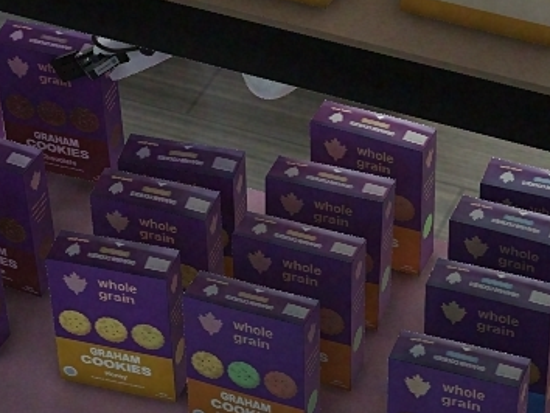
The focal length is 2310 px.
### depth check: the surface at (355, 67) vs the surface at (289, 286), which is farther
The surface at (289, 286).

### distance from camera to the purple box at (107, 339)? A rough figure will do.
2.5 m.

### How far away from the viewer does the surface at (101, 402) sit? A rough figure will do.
2.5 m.

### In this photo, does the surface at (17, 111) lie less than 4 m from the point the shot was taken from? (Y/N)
Y.

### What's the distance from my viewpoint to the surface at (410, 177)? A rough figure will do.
2.6 m.

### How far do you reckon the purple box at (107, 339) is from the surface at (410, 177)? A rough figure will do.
0.4 m.

